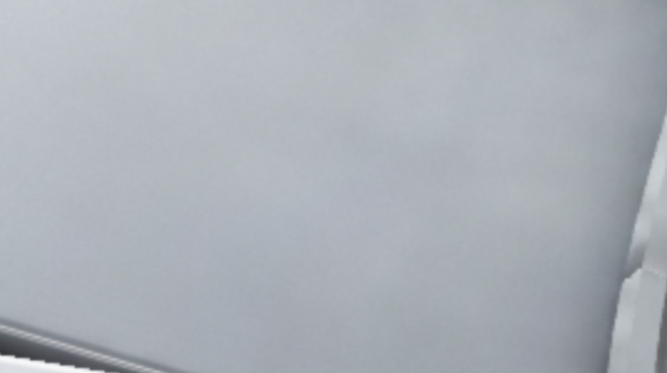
the spot at pixel (588, 359) depth (from camera) - 49 cm
3D distance between the spot at pixel (222, 58) and the spot at pixel (665, 297) - 6 cm
line length the spot at pixel (83, 252) to the spot at pixel (135, 16) - 5 cm
the spot at pixel (633, 314) z distance from camera - 49 cm
depth at the spot at pixel (665, 297) - 50 cm
lens-to-spot at pixel (511, 284) distance - 50 cm
the spot at pixel (135, 16) camera distance - 53 cm
the spot at pixel (222, 58) range from camera - 53 cm
